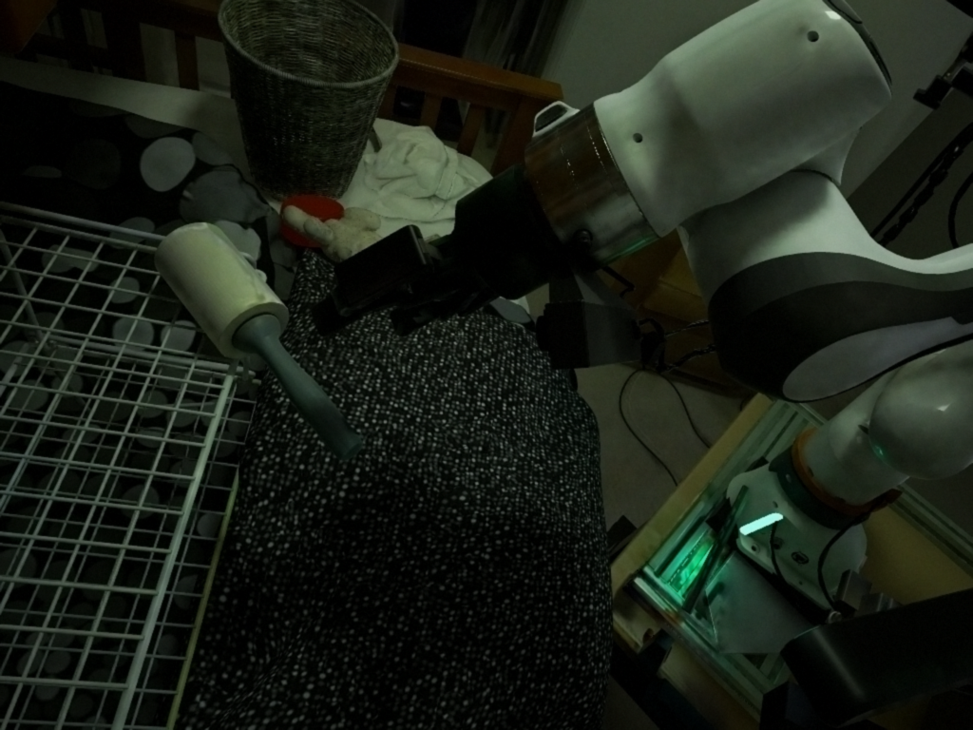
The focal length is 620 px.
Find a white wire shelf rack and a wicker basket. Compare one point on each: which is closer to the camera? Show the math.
White wire shelf rack: pixel (223, 526), depth ≈ 62.0 cm
Wicker basket: pixel (285, 172), depth ≈ 107.4 cm
Compare the depths: 62.0 < 107.4
Closer to the camera: white wire shelf rack
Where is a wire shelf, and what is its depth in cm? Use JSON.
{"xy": [129, 693], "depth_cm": 36.4}
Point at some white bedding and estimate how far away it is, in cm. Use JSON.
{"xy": [420, 163], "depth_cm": 122.9}
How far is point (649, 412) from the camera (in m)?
2.139
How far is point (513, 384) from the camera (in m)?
0.793
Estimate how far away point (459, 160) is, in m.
1.351
